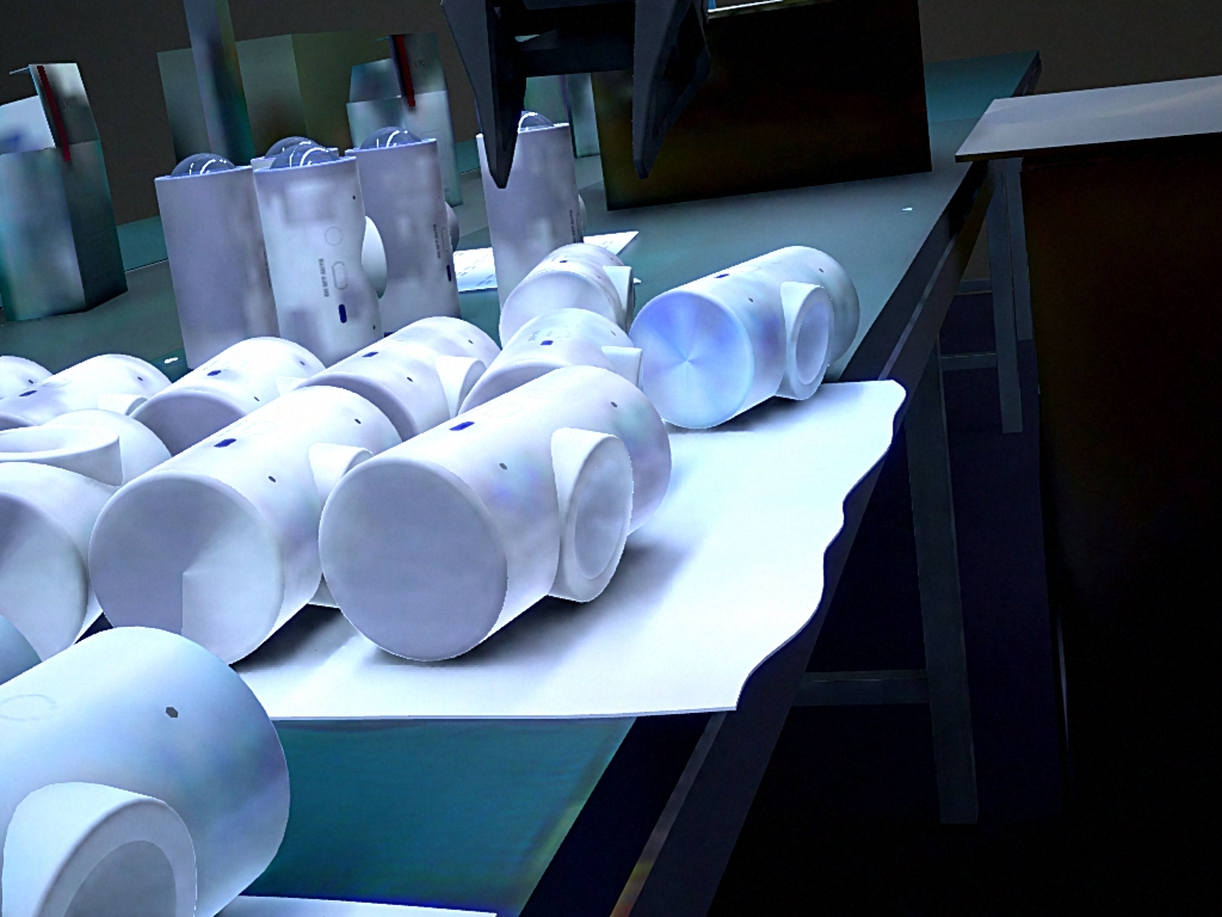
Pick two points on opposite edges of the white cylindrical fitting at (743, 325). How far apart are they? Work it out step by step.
Real size ≈ 4.7 cm
Edge pixels: (725, 269), (768, 397)
Apparent size = √((768 − 725)² + (397 − 269)²) = 135 px
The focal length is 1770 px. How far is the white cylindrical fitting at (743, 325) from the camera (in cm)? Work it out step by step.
Depth = focal length × real size ÷ apparent size = 1770 × 4.7 ÷ 135 = 61.6 cm
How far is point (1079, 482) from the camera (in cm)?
118.8
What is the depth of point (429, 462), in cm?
38.2
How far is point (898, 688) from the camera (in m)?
1.932
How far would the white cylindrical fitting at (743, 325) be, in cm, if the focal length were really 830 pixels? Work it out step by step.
Depth = focal length × real size ÷ apparent size = 830 × 4.7 ÷ 135 = 28.9 cm
